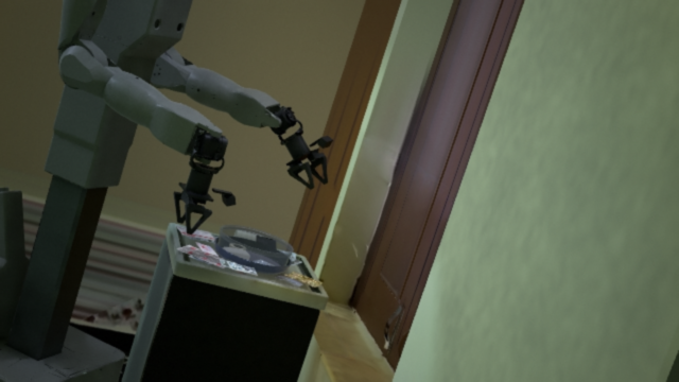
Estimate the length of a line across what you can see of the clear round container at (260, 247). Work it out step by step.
True size ~ 17.9 cm
Edges: (219, 233), (289, 256)
Size in pixels = sqrt((289 - 219)**2 + (256 - 233)**2) = 74 px
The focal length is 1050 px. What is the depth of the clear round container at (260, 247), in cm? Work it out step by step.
Distance from the camera = focal length * true size / size in pixels = 1050 * 17.9 / 74 = 254.0 cm
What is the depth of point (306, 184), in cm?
302.8
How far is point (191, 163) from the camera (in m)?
2.583
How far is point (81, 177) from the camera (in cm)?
292.7
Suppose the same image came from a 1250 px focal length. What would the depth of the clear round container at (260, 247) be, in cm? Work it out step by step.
Distance from the camera = focal length * true size / size in pixels = 1250 * 17.9 / 74 = 302.4 cm
